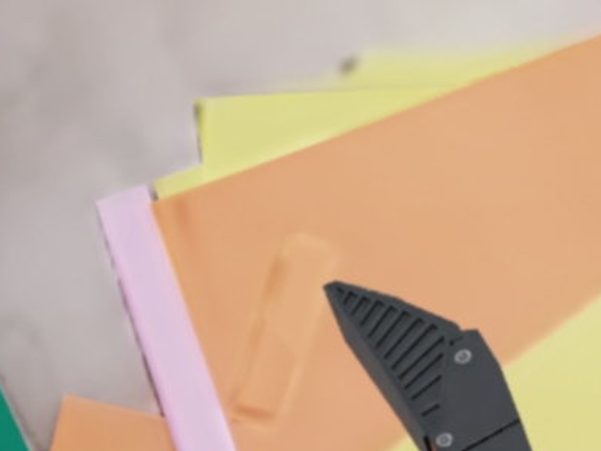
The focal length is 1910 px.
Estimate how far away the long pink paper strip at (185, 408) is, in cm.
68.2
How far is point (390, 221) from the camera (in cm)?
70.4
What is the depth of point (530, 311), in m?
0.69
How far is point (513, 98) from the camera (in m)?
0.71
